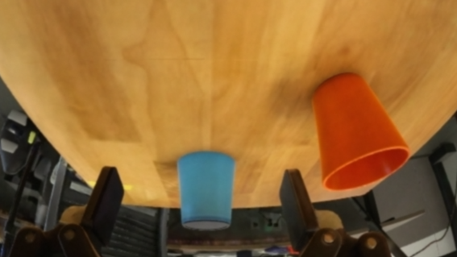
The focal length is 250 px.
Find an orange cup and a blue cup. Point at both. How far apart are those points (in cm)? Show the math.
Orange cup: at (346, 151), depth ≈ 15.7 cm
Blue cup: at (217, 187), depth ≈ 27.7 cm
Difference across the image ≈ 11.1 cm
Depth difference = 27.7 - 15.7 = 12.0 cm
Straight-line distance = √(difference across the image² + depth difference²) = √(11.1² + 12.0²) = 16.3 cm
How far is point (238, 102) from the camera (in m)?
0.234
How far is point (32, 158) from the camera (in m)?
0.546
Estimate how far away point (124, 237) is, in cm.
70.8
